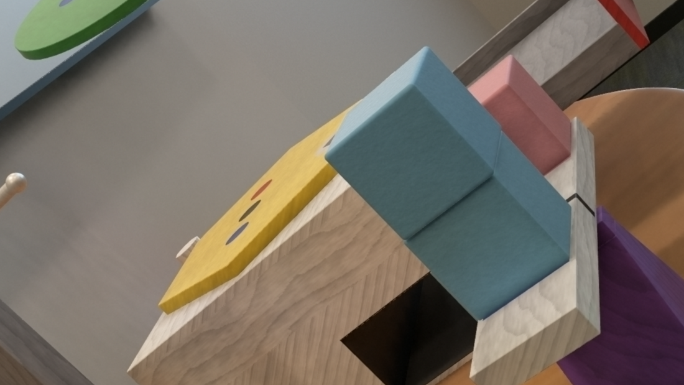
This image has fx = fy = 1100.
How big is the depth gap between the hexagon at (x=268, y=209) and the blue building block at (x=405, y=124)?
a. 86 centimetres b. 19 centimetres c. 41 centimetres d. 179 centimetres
b
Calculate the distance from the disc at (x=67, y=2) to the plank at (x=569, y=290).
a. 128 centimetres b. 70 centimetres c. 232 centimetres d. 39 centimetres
d
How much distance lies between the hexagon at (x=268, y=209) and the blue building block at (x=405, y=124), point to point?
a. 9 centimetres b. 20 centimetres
b
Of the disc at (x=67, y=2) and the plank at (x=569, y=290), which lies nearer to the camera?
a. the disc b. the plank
b
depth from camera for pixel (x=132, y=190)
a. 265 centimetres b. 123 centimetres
b
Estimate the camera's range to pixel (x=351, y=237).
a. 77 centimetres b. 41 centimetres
b
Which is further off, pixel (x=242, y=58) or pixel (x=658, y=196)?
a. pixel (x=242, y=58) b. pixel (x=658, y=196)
a
